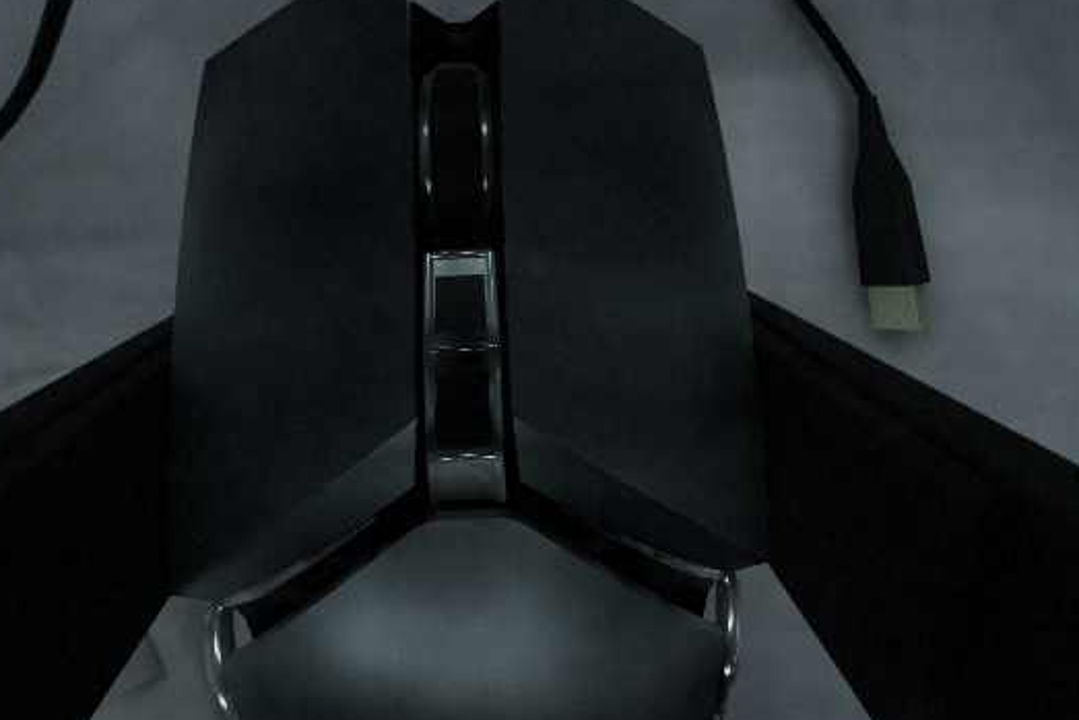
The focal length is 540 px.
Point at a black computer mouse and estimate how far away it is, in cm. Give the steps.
Location: (452, 529)
Endpoints: (171, 353), (752, 353)
Size in pixels = 752 - 171 = 581 px
Actual size ≈ 6.2 cm
Depth = focal length × actual size / size in pixels = 540 × 6.2 / 581 = 5.8 cm
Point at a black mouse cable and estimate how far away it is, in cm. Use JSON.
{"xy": [896, 221], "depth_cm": 13.6}
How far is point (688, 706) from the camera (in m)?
0.06
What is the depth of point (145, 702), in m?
0.12
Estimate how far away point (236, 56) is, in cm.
6.3
